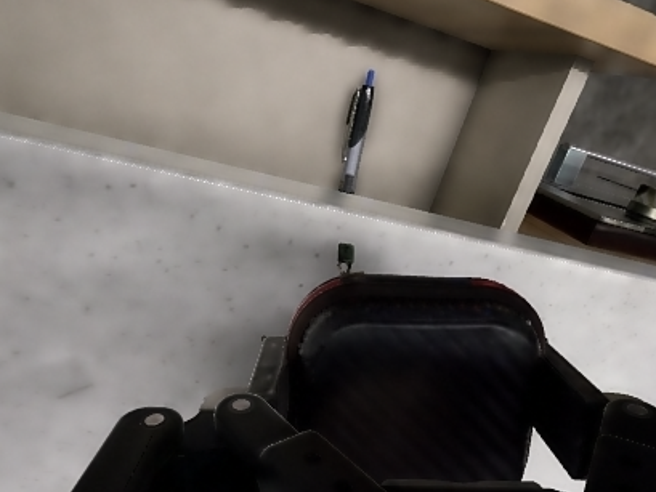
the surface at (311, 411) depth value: 134 mm.
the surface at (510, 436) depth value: 140 mm.
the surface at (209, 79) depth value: 308 mm.
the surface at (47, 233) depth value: 165 mm.
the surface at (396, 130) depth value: 350 mm.
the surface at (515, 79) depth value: 313 mm.
